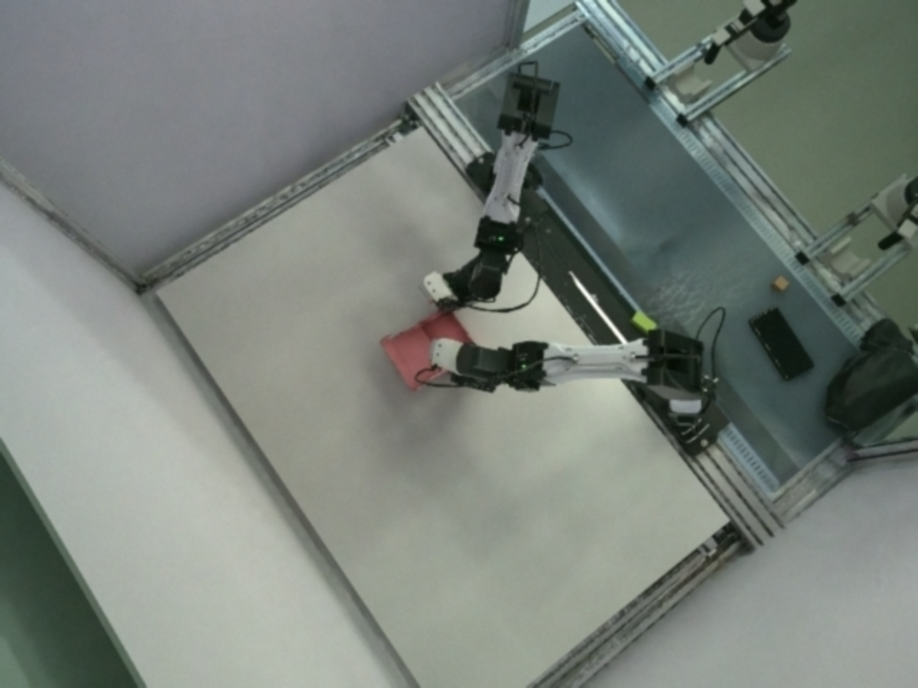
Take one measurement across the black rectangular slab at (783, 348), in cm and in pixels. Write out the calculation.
Actual span ~ 15.7 cm
Endpoints: (761, 312), (800, 374)
Span in the image = sqrt((800 - 761)**2 + (374 - 312)**2) = 73 px
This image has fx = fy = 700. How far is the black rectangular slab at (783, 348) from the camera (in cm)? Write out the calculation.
Depth = focal length * actual span / span in the image = 700 * 15.7 / 73 = 150.5 cm
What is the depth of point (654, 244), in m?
1.601
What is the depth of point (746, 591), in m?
1.310
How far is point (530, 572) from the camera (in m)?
1.416
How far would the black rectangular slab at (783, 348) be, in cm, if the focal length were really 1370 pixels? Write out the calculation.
Depth = focal length * actual span / span in the image = 1370 * 15.7 / 73 = 294.6 cm
